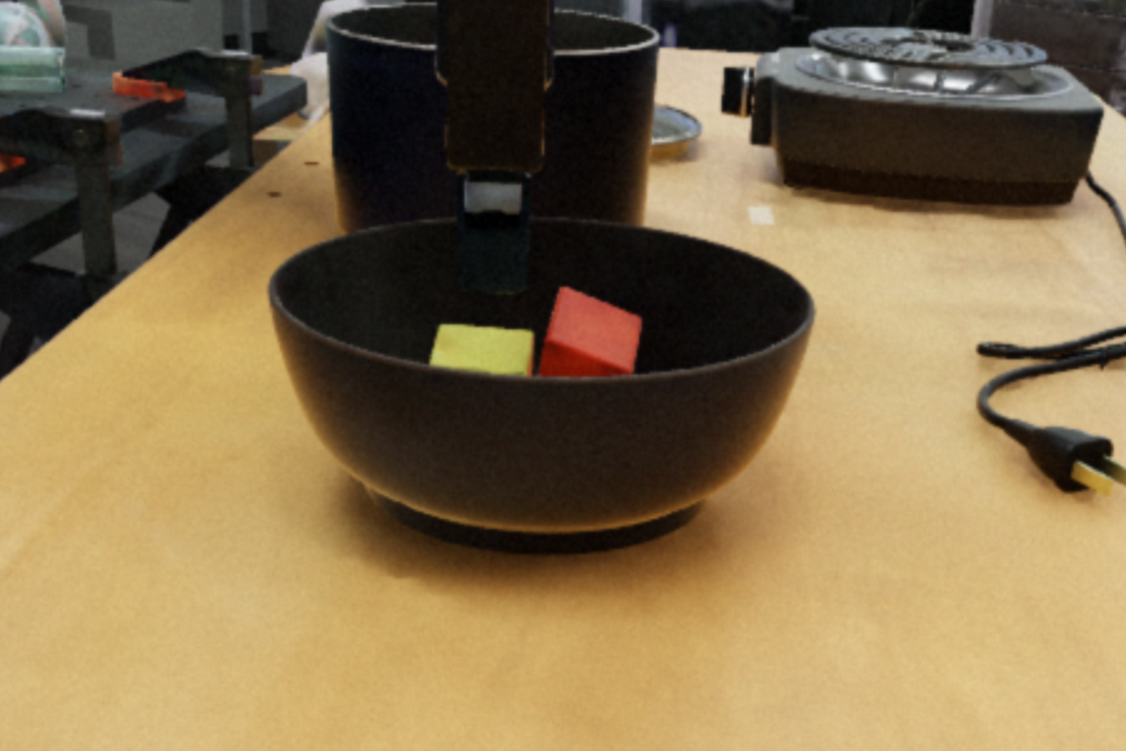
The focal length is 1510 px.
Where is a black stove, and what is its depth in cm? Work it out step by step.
Location: (974, 125)
Endpoints: (722, 99), (1098, 130)
Span in pixels = √((1098 − 722)² + (130 − 99)²) = 377 px
Actual span ≈ 22.1 cm
Distance from the camera = focal length × actual span / span in pixels = 1510 × 22.1 / 377 = 88.5 cm
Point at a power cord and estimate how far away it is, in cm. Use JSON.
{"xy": [1052, 447], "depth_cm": 52.0}
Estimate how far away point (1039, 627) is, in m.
0.434
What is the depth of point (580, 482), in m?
0.424
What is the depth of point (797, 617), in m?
0.432
